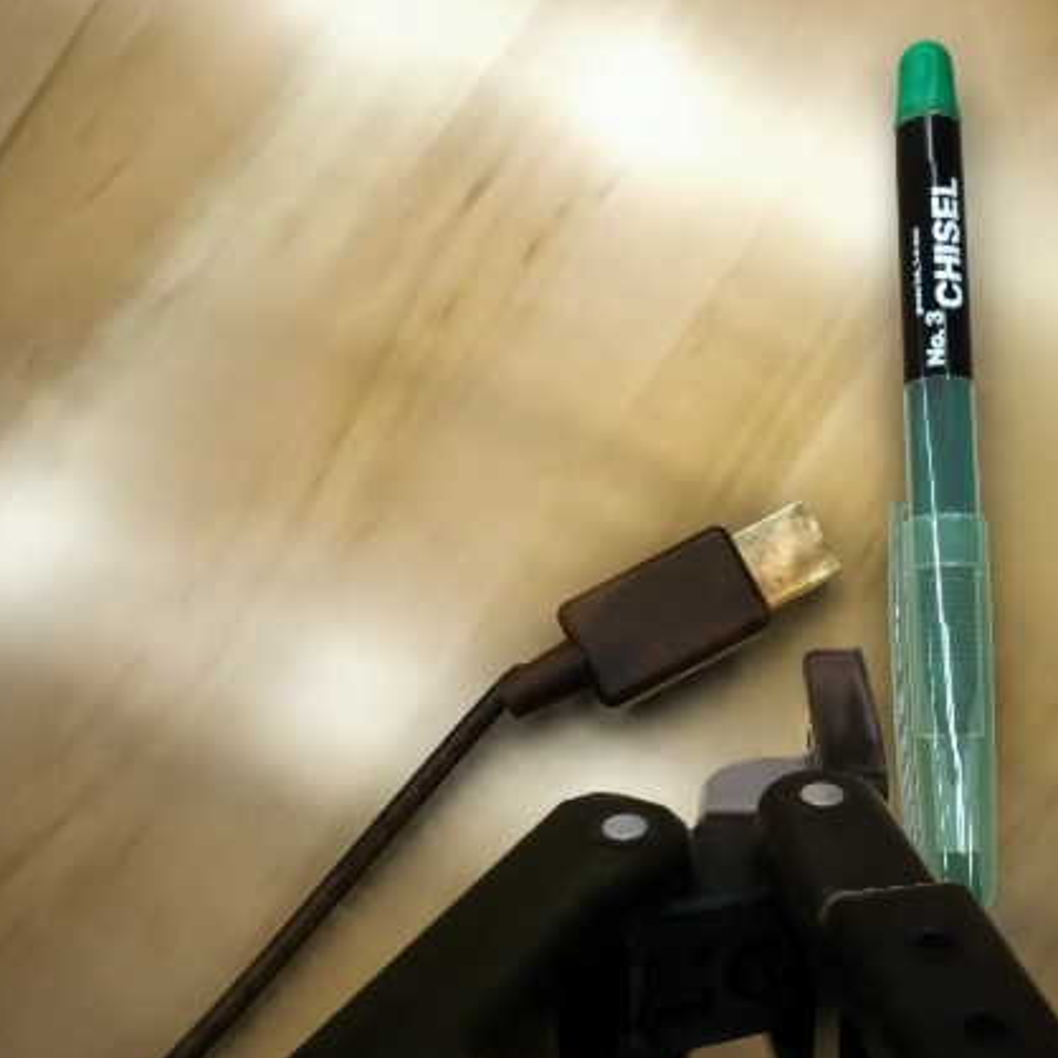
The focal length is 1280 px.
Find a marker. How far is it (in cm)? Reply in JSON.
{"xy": [925, 115], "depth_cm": 19.8}
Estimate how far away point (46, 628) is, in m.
0.194
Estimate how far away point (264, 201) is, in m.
0.207
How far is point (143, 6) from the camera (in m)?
0.215
